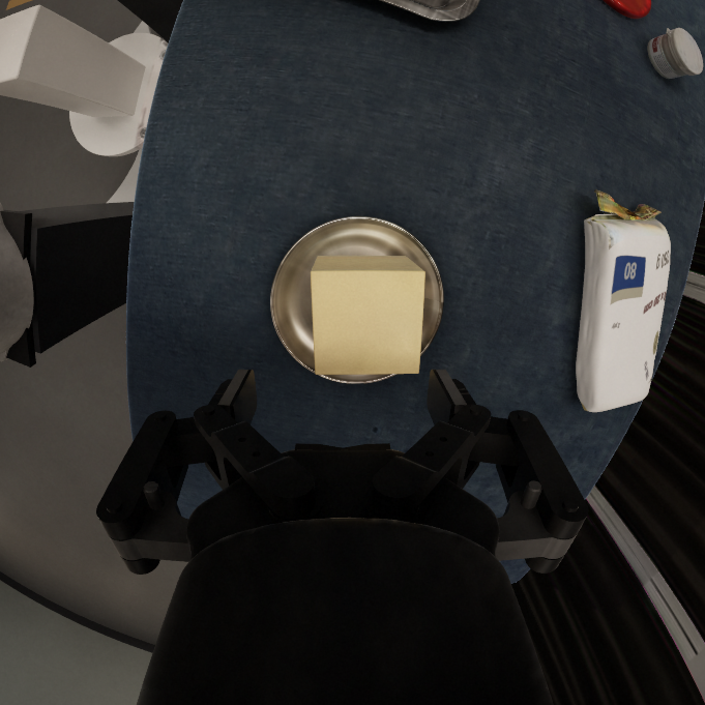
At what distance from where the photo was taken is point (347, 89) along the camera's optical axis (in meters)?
0.227

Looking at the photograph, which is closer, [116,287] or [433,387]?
[433,387]

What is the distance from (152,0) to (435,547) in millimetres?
707

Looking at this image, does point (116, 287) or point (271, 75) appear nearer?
point (271, 75)

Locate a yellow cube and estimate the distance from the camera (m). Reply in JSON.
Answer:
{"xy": [388, 322], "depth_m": 0.227}

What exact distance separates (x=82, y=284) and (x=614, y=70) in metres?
0.640

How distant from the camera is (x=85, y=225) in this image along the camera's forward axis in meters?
0.332

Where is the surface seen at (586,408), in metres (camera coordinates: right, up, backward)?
(0.232, -0.058, -0.308)

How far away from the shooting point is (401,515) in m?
0.084

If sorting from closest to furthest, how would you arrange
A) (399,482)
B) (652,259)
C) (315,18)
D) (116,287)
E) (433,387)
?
(399,482), (433,387), (315,18), (652,259), (116,287)

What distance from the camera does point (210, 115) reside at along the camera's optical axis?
229mm

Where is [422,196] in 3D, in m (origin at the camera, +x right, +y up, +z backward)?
(0.056, 0.121, -0.263)

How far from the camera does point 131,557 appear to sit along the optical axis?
79 mm

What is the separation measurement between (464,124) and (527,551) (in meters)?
0.285

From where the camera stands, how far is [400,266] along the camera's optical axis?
22.9cm

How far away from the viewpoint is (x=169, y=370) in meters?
0.312

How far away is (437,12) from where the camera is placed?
18.6 cm

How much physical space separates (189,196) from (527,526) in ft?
0.987
